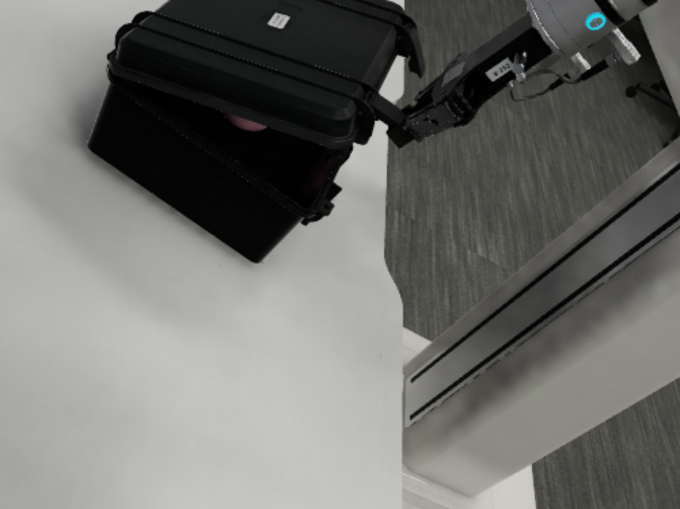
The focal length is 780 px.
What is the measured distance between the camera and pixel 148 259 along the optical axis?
0.689 metres

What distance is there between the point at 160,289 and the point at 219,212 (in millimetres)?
94

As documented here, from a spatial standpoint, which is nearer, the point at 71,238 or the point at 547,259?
the point at 71,238

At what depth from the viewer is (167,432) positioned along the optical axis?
594 millimetres

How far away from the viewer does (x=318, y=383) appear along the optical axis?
71.2 centimetres

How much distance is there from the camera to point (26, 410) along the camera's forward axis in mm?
541

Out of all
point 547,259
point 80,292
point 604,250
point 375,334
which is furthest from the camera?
point 547,259

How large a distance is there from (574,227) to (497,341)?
0.652 feet

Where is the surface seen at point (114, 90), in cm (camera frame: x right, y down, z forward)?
(-19.4, -14.1, 66.6)

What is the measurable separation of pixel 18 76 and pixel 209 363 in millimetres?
337

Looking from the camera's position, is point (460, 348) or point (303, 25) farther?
point (460, 348)

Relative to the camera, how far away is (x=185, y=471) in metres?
0.582

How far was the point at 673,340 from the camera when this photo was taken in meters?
0.980

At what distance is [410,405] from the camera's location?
1.295 m

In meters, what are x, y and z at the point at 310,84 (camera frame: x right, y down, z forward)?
(-0.025, -0.141, 0.651)

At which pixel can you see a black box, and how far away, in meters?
(244,190), 0.693 meters

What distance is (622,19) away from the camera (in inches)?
21.95

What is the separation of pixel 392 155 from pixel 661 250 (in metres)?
1.606
